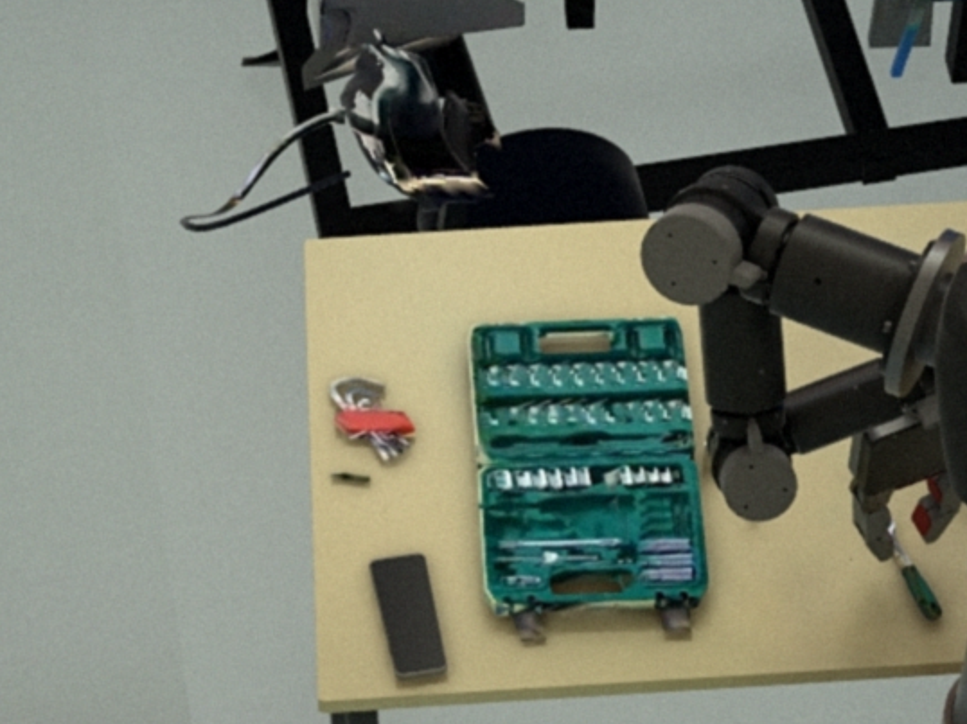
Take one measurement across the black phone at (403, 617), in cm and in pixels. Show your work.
Physical size ≈ 6.1 cm
Opposite edges: (382, 622), (436, 611)
Size in the image = √((436 − 382)² + (622 − 611)²) = 55 px
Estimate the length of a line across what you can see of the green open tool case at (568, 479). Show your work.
Physical size ≈ 24.8 cm
Opposite edges: (478, 486), (697, 470)
Size in the image = √((697 − 478)² + (486 − 470)²) = 220 px
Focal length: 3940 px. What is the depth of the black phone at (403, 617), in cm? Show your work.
Distance from the camera = focal length × physical size ÷ size in the image = 3940 × 6.1 ÷ 55 = 437.0 cm
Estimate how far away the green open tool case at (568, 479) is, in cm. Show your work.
Distance from the camera = focal length × physical size ÷ size in the image = 3940 × 24.8 ÷ 220 = 444.1 cm
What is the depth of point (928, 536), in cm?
436.2
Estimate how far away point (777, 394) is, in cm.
390.5
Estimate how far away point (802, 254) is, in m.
3.740
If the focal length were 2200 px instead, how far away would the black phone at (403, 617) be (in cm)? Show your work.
Distance from the camera = focal length × physical size ÷ size in the image = 2200 × 6.1 ÷ 55 = 244.0 cm
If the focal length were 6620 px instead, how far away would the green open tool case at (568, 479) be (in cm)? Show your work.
Distance from the camera = focal length × physical size ÷ size in the image = 6620 × 24.8 ÷ 220 = 746.3 cm
